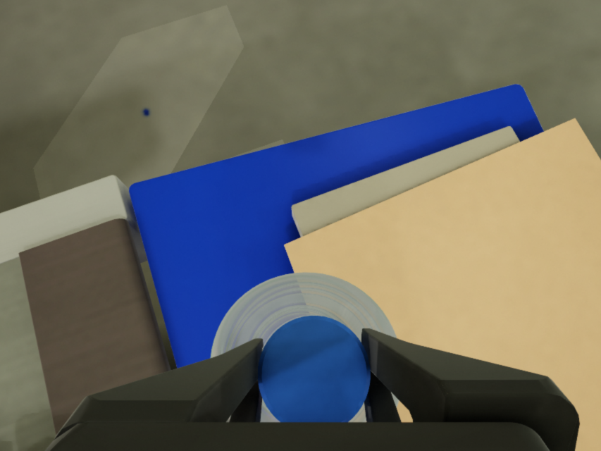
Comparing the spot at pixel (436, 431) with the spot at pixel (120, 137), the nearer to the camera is the spot at pixel (436, 431).
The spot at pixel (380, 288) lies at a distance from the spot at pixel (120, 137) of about 1.31 meters.
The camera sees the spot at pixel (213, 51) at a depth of 1.64 meters.
